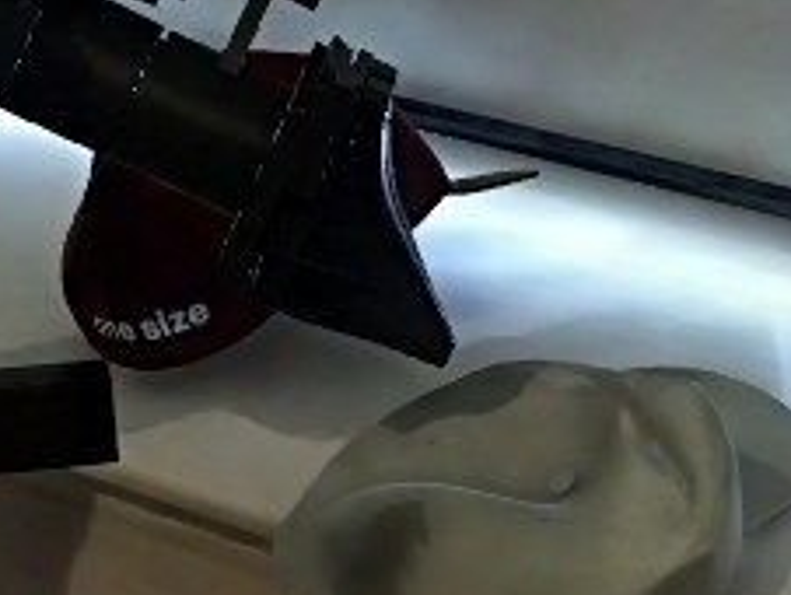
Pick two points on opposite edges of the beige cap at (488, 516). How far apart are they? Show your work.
True size ≈ 20.9 cm
Edges: (287, 516), (780, 516)
Size in pixels = 780 - 287 = 493 px
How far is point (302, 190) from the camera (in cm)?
114.9
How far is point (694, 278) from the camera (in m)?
1.54
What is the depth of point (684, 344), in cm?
145.2
